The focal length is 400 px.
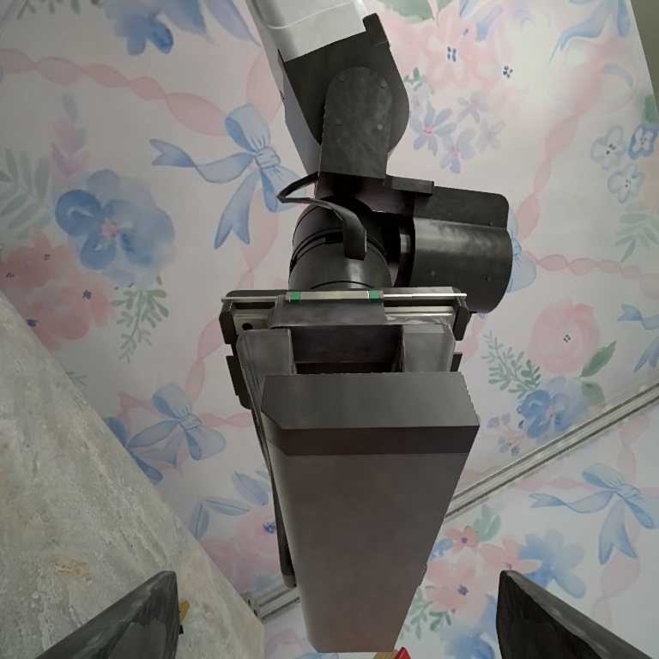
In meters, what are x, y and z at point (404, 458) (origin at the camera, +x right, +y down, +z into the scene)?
(0.013, 0.022, 0.069)

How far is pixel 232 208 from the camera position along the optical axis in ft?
1.832

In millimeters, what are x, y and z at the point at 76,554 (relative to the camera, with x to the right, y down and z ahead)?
(-248, 221, 397)

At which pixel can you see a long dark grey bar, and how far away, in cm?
[384,472], 7.2 cm

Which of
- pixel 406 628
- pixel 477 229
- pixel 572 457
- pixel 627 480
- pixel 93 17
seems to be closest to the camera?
pixel 477 229

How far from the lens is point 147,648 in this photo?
0.066 metres

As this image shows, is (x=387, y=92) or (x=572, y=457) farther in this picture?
(x=572, y=457)

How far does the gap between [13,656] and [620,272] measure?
0.901m

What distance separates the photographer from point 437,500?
0.260 feet

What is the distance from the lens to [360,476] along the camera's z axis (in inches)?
2.87

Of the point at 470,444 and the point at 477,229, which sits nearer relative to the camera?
the point at 470,444

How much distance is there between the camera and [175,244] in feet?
1.836

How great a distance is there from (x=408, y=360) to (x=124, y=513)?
49.8 centimetres

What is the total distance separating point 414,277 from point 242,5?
0.493 metres

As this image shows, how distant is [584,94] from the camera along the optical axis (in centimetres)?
59.3

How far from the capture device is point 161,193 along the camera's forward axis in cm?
54.2

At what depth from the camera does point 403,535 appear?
90 mm

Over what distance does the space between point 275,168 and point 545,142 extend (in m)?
0.402
